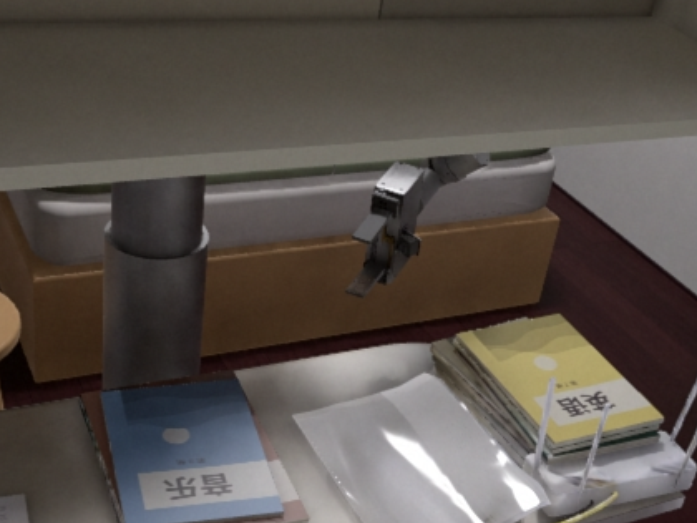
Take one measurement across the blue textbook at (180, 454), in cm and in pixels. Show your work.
Physical size ≈ 18.5 cm
Edge pixels: (113, 462), (261, 445)
Size in the image = √((261 - 113)² + (462 - 445)²) = 149 px
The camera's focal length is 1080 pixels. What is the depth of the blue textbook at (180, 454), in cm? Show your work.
Distance from the camera = focal length · physical size / size in the image = 1080 · 18.5 / 149 = 134.1 cm
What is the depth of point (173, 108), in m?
0.878
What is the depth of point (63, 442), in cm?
136.6
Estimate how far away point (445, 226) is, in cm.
300.1
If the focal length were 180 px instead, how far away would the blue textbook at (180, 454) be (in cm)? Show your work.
Distance from the camera = focal length · physical size / size in the image = 180 · 18.5 / 149 = 22.3 cm
